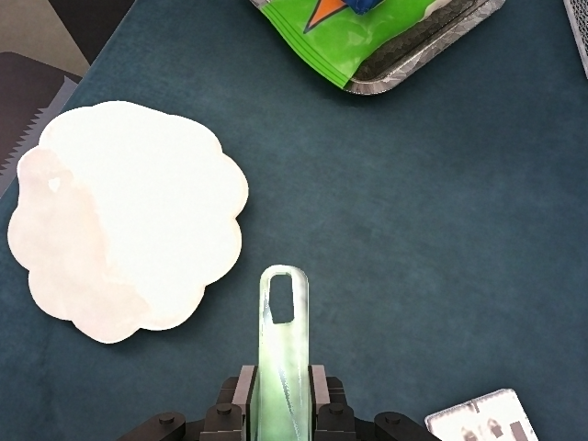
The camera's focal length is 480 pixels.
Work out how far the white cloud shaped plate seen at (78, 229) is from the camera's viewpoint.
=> 32.3 cm
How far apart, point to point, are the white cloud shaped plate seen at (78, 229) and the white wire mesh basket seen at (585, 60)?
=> 40.9 cm
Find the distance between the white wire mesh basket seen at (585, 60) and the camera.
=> 39.0 cm
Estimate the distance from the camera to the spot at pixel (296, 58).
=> 39.7 cm
